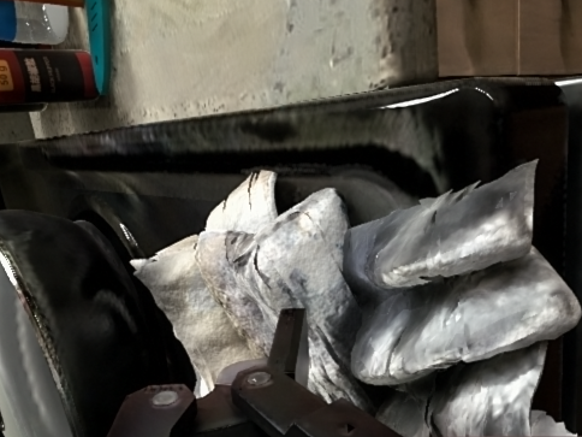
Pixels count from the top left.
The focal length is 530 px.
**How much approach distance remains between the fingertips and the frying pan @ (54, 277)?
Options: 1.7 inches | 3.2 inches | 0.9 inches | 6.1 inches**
6.1 inches

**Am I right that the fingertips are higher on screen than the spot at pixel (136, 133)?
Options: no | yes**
no

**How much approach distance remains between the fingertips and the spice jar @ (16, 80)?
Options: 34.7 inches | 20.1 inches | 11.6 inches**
11.6 inches

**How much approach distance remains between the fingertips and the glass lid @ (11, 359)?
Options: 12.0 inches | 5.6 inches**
5.6 inches

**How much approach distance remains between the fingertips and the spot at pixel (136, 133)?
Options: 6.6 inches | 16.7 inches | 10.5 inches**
6.6 inches

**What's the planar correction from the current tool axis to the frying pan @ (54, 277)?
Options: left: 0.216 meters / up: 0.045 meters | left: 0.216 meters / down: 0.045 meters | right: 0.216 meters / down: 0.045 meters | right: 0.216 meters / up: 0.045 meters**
left: 0.216 meters / down: 0.045 meters

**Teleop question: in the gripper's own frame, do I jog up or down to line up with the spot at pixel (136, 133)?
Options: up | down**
up

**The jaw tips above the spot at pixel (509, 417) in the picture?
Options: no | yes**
yes

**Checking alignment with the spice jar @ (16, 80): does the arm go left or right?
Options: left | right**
left

